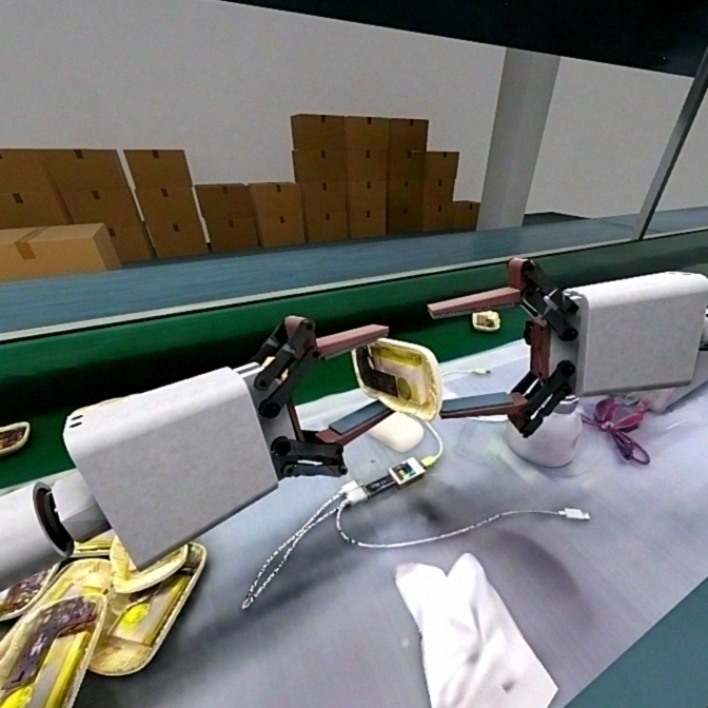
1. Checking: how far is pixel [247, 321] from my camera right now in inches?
32.4
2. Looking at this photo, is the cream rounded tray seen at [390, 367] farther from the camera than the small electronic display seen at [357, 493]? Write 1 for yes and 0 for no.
0
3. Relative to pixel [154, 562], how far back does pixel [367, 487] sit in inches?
7.8
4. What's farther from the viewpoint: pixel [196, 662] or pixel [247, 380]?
pixel [196, 662]
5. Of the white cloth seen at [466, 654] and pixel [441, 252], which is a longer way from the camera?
pixel [441, 252]
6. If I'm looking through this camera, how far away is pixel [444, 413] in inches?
10.6
